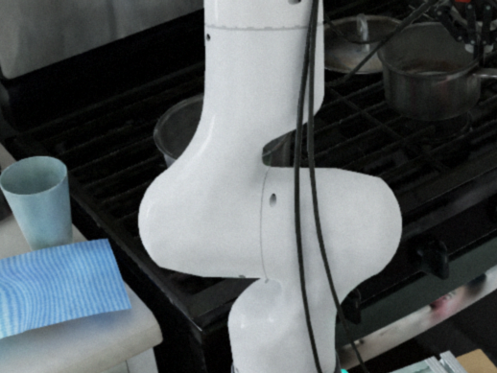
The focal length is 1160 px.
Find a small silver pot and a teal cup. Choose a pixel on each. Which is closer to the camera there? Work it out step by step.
Small silver pot: pixel (420, 68), depth ≈ 179.3 cm
Teal cup: pixel (50, 204), depth ≈ 153.4 cm
Comparison: 153.4 < 179.3
Closer to the camera: teal cup
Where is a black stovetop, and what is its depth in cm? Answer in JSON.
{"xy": [496, 157], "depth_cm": 170.3}
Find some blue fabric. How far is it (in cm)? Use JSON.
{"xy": [95, 284], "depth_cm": 151.5}
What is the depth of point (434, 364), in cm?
148.7
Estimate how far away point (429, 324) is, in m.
1.714
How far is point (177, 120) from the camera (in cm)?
165.7
